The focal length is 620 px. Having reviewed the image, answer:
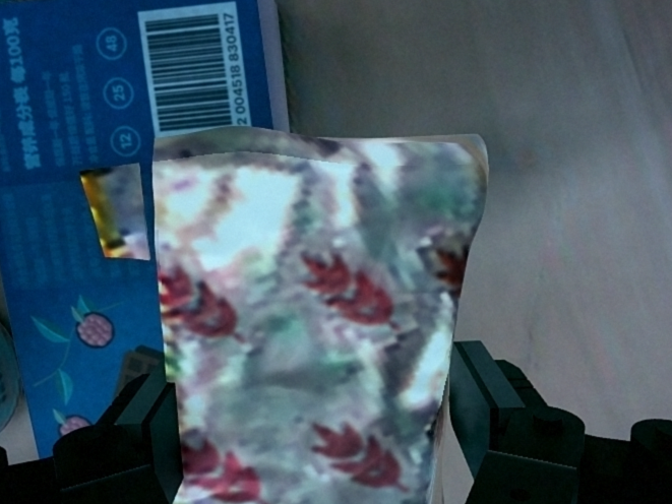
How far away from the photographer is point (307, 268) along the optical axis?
12.8 centimetres

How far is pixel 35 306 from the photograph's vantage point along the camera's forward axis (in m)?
0.210

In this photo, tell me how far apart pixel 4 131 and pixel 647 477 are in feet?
0.650

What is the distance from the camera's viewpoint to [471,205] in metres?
0.129

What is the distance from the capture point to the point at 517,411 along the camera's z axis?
4.37 inches

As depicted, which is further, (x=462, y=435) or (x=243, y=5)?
(x=243, y=5)

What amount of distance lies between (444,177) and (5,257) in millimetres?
155

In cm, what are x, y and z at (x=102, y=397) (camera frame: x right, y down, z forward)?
(-8.1, 5.1, 21.6)

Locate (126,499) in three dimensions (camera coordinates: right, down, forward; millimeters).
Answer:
(-27, 32, 81)

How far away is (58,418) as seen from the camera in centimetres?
21.9

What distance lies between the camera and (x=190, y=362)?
129mm

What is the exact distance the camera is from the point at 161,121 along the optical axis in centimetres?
19.6

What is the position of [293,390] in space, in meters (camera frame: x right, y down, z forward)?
(-0.009, 0.030, 0.133)

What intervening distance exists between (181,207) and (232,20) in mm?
90

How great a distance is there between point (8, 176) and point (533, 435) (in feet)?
0.585

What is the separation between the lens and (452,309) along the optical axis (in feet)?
0.429

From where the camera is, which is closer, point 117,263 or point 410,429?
point 410,429

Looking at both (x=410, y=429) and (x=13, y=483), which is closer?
(x=13, y=483)

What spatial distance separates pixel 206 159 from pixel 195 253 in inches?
0.76

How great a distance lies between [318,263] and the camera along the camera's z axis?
0.418ft

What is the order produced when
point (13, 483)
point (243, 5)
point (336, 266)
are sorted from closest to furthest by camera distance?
1. point (13, 483)
2. point (336, 266)
3. point (243, 5)

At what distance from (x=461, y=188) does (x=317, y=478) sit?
0.069 m

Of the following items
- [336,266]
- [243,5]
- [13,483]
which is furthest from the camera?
[243,5]
